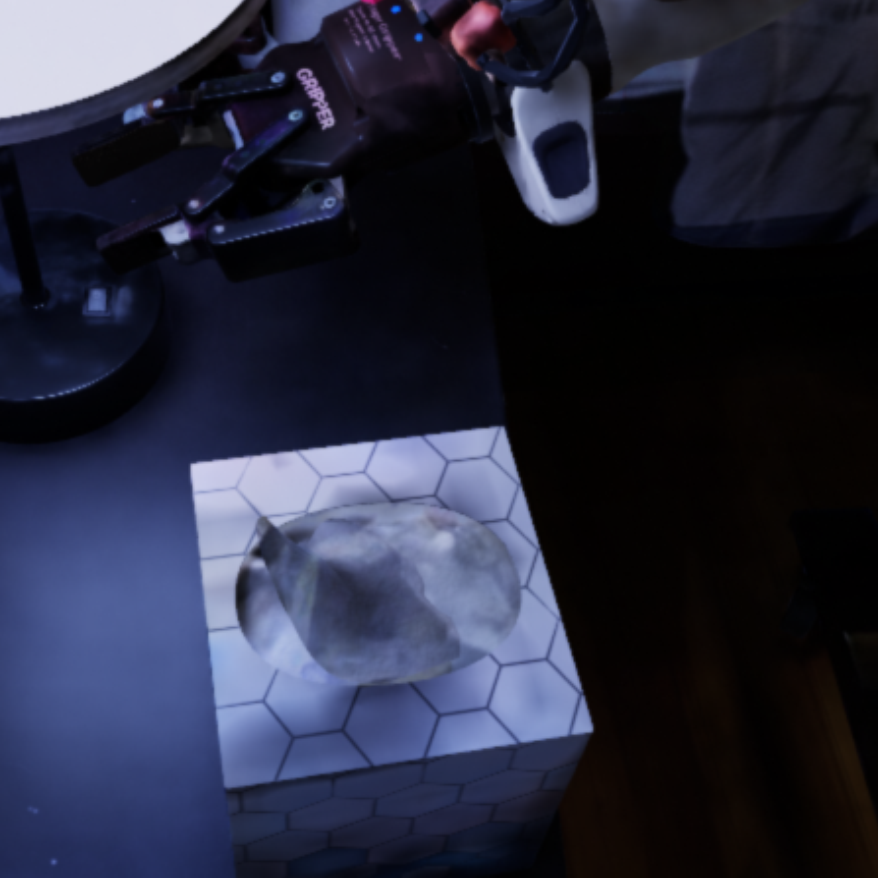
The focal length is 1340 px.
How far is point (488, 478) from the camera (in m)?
0.452
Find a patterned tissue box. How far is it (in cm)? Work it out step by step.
Pixel: (474, 733)
Edges: (212, 682), (567, 642)
Size in pixels = √((567 − 212)² + (682 − 642)²) = 357 px
Physical size ≈ 10.9 cm
Depth = focal length × physical size / size in pixels = 1340 × 10.9 / 357 = 40.9 cm
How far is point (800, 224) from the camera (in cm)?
111.2
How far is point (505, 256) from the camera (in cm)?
114.3
